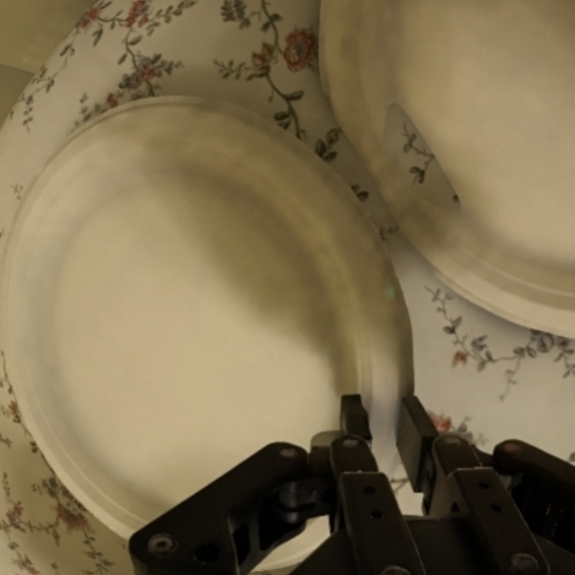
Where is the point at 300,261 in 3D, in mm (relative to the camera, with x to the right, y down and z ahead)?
(6, -11, 182)

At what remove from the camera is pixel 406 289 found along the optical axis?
0.763 feet

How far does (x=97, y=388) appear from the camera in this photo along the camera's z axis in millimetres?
236

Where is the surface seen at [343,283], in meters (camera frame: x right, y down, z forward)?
(0.021, -0.001, 0.163)

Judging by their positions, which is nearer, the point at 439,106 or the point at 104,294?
the point at 439,106

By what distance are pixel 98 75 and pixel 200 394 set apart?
0.763 ft

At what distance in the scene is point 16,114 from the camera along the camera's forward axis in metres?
0.298

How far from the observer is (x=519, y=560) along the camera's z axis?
0.061m

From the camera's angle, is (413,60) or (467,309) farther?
(467,309)

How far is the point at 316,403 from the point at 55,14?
48.1cm

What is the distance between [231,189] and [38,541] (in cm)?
46.2

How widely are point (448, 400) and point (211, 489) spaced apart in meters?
0.179

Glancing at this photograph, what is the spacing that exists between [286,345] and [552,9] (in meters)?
0.199

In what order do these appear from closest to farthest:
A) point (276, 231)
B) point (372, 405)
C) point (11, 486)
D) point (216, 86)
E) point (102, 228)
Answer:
1. point (372, 405)
2. point (276, 231)
3. point (102, 228)
4. point (216, 86)
5. point (11, 486)

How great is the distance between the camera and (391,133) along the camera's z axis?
217 millimetres

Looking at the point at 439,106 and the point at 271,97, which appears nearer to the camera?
the point at 439,106

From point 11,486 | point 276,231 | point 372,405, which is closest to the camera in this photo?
point 372,405

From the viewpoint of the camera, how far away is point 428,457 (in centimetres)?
12.3

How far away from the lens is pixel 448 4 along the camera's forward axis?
0.171 m

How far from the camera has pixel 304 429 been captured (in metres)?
0.193

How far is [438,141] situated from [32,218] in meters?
0.227

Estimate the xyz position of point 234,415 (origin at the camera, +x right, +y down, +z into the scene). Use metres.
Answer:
(-0.026, 0.062, 0.205)

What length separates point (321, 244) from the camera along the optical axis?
16.5 cm
